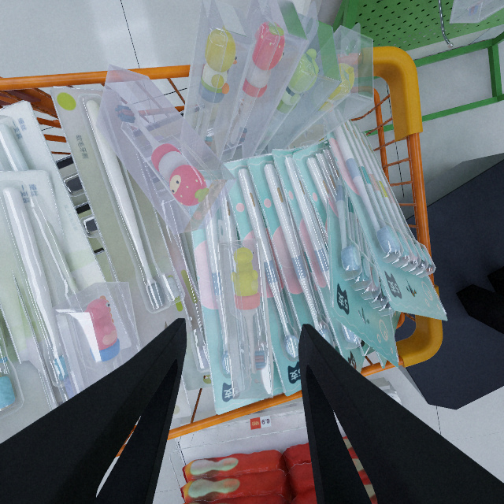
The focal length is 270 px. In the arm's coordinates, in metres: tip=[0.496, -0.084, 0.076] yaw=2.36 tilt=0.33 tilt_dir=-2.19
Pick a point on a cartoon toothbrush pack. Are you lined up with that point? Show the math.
Cartoon toothbrush pack: at (242, 350)
Going straight down, the gripper lands at: (252, 273)
Gap right in the picture ≈ -0.004 m
Gap up in the picture ≈ -0.059 m
Picture right, in the arm's axes = (cos(yaw), sin(yaw)) = (cos(2.36), sin(2.36)) = (-0.710, 0.704)
Picture up, in the arm's axes = (-sin(yaw), cos(yaw)) = (-0.704, -0.710)
Move = gap right × picture right + gap up × picture up = -0.004 × (-0.710, 0.704) + (-0.059) × (-0.704, -0.710) = (0.044, 0.039) m
Goal = tip + move = (0.496, -0.084) + (0.044, 0.039) = (0.540, -0.045) m
Distance to move = √(0.044² + 0.039²) = 0.059 m
Lined up (within 0.02 m)? 0.059 ≥ 0.02, so no
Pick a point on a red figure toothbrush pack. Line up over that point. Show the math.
Red figure toothbrush pack: at (277, 59)
Going straight down, the gripper lands at: (252, 273)
Gap right in the picture ≈ 0.009 m
Gap up in the picture ≈ 0.148 m
Picture right, in the arm's axes = (cos(yaw), sin(yaw)) = (cos(2.36), sin(2.36)) = (-0.710, 0.704)
Picture up, in the arm's axes = (-sin(yaw), cos(yaw)) = (-0.704, -0.710)
Move = gap right × picture right + gap up × picture up = 0.009 × (-0.710, 0.704) + 0.148 × (-0.704, -0.710) = (-0.111, -0.099) m
Goal = tip + move = (0.496, -0.084) + (-0.111, -0.099) = (0.385, -0.183) m
Distance to move = √((-0.111)² + (-0.099)²) = 0.149 m
Lined up to begin with (within 0.02 m)? 0.149 ≥ 0.02, so no
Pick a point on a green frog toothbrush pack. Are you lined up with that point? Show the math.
Green frog toothbrush pack: at (319, 69)
Going straight down, the gripper lands at: (252, 273)
Gap right in the picture ≈ 0.038 m
Gap up in the picture ≈ 0.145 m
Picture right, in the arm's axes = (cos(yaw), sin(yaw)) = (cos(2.36), sin(2.36)) = (-0.710, 0.704)
Picture up, in the arm's axes = (-sin(yaw), cos(yaw)) = (-0.704, -0.710)
Move = gap right × picture right + gap up × picture up = 0.038 × (-0.710, 0.704) + 0.145 × (-0.704, -0.710) = (-0.129, -0.076) m
Goal = tip + move = (0.496, -0.084) + (-0.129, -0.076) = (0.367, -0.160) m
Distance to move = √((-0.129)² + (-0.076)²) = 0.150 m
Lined up (within 0.02 m)? 0.150 ≥ 0.02, so no
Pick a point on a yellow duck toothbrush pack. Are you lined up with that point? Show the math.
Yellow duck toothbrush pack: at (229, 60)
Going straight down, the gripper lands at: (252, 273)
Gap right in the picture ≈ -0.023 m
Gap up in the picture ≈ 0.147 m
Picture right, in the arm's axes = (cos(yaw), sin(yaw)) = (cos(2.36), sin(2.36)) = (-0.710, 0.704)
Picture up, in the arm's axes = (-sin(yaw), cos(yaw)) = (-0.704, -0.710)
Move = gap right × picture right + gap up × picture up = -0.023 × (-0.710, 0.704) + 0.147 × (-0.704, -0.710) = (-0.087, -0.121) m
Goal = tip + move = (0.496, -0.084) + (-0.087, -0.121) = (0.409, -0.205) m
Distance to move = √((-0.087)² + (-0.121)²) = 0.149 m
Lined up (within 0.02 m)? 0.149 ≥ 0.02, so no
